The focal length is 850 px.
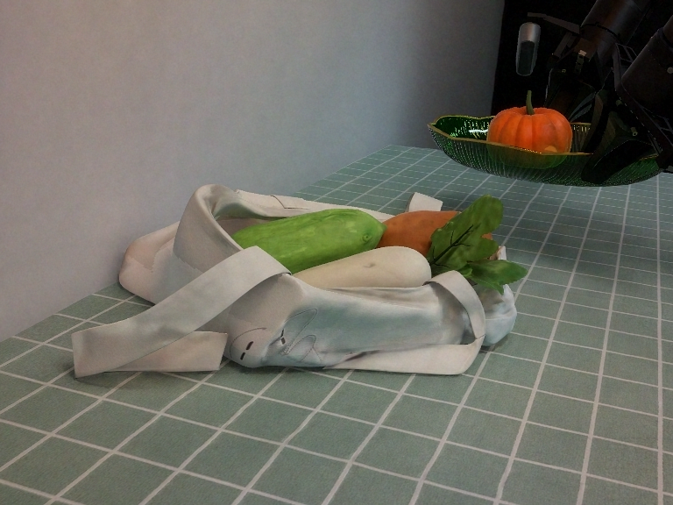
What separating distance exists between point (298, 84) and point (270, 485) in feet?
2.180

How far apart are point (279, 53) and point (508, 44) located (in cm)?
163.2

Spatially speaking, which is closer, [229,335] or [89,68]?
[229,335]

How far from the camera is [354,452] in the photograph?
463mm

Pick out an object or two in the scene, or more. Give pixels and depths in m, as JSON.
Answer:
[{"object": "white cloth bag", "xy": [396, 330], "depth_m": 0.563}]

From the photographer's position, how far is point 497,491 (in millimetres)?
438

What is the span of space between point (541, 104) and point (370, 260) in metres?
1.993

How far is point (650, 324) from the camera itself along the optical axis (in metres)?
0.694

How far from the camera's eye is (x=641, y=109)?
2.208 ft

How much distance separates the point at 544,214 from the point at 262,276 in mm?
614

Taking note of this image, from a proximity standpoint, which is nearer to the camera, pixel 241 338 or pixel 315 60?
pixel 241 338

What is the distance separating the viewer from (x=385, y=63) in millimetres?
1354

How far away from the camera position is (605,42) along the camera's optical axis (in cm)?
96.4

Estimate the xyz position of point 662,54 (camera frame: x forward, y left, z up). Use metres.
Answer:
(0.655, -0.251, 0.152)

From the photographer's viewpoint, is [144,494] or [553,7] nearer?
[144,494]

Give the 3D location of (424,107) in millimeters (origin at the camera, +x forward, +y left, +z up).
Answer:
(1673, -173, 285)

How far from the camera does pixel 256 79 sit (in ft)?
2.937

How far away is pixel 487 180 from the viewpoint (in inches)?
48.11
